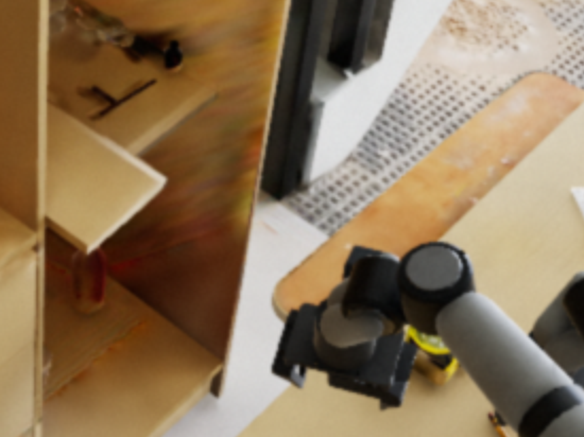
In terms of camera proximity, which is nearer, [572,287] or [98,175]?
[572,287]

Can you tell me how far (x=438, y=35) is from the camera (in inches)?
132.27

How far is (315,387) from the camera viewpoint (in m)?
1.615

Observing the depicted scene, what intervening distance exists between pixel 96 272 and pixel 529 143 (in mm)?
802

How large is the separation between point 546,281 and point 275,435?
0.412 m

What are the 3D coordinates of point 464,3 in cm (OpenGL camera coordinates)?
(39.4, 49.7, -341.9)

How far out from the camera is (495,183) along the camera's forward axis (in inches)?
74.95

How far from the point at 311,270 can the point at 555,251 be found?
29.9cm

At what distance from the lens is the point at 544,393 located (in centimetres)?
116.1

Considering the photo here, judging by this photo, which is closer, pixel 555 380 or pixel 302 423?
pixel 555 380

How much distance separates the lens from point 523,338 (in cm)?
120.1

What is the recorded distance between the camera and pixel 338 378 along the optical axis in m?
1.381

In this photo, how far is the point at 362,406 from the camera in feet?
5.269

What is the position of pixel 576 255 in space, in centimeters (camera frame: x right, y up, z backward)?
(34.1, -4.4, -180.8)

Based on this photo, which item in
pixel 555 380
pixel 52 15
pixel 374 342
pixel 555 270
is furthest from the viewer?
pixel 52 15

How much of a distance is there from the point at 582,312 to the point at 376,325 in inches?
9.57

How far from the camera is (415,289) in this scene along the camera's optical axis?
4.069 feet

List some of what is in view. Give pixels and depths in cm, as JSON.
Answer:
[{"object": "wood panel", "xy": [73, 196], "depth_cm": 187.4}]
